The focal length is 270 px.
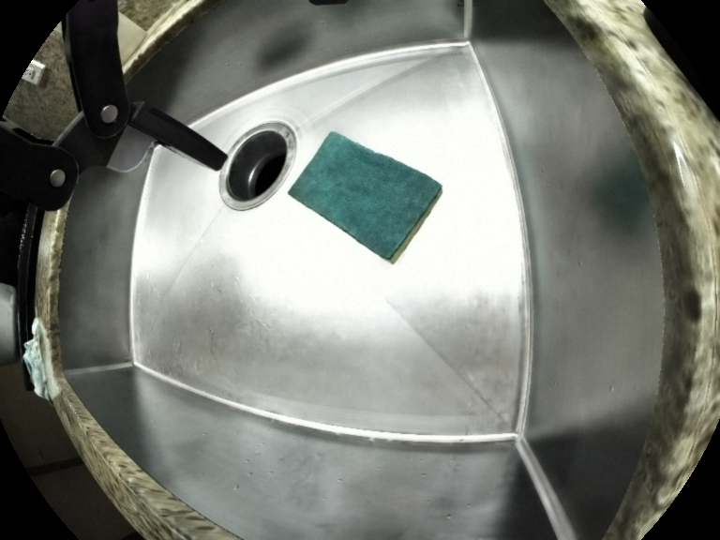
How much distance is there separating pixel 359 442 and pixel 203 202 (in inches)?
12.51

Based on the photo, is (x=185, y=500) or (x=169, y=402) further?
(x=169, y=402)

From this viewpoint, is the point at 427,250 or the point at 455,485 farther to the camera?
the point at 427,250

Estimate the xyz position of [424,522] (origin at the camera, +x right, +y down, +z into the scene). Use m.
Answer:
(0.033, 0.129, 0.091)

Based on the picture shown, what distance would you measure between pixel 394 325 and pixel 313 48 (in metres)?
0.298

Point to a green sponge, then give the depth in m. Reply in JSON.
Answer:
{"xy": [383, 220], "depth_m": 0.194}

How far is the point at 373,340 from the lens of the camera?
20.7 cm

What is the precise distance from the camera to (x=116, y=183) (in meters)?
0.290

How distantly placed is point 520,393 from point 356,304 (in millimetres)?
150

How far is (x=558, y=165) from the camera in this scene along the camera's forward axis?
0.349 ft

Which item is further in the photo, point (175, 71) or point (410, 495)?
point (175, 71)

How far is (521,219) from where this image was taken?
0.572ft

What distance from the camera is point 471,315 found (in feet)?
0.606

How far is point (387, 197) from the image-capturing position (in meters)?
0.196

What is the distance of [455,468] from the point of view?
138 mm

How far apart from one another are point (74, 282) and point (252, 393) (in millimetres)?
316

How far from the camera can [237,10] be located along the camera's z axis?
0.507ft

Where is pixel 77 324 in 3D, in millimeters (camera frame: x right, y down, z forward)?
(-403, 78, 224)
